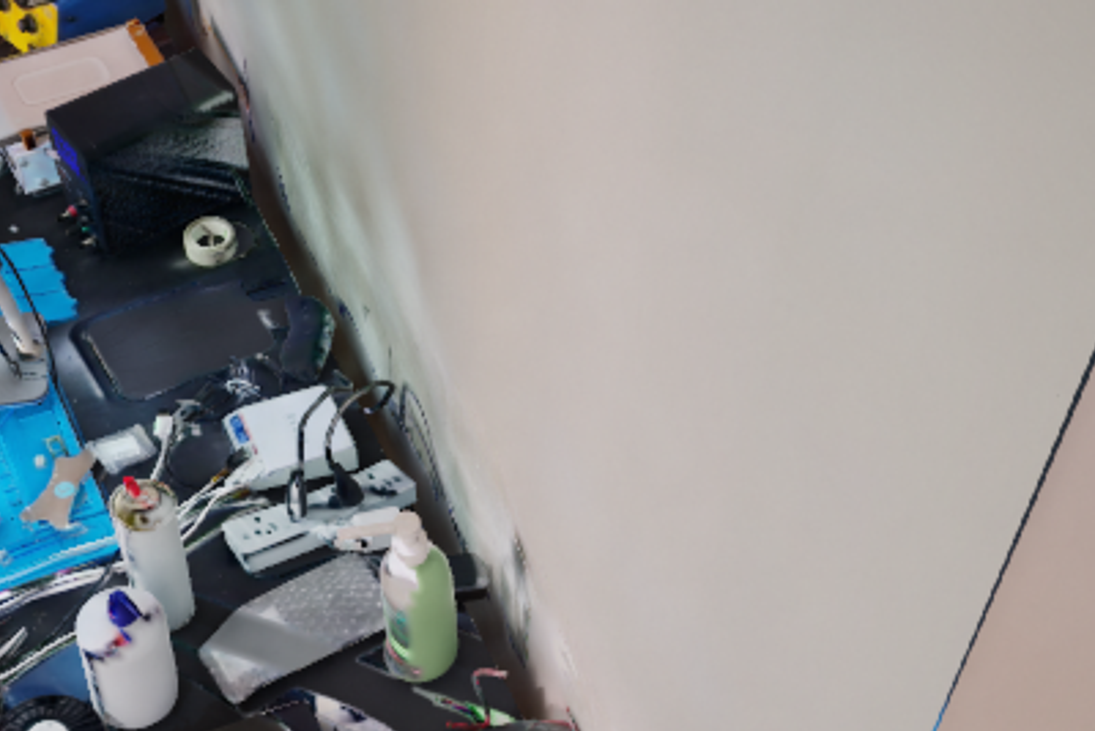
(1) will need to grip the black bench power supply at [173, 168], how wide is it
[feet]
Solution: I'd put it at 0.7 feet.
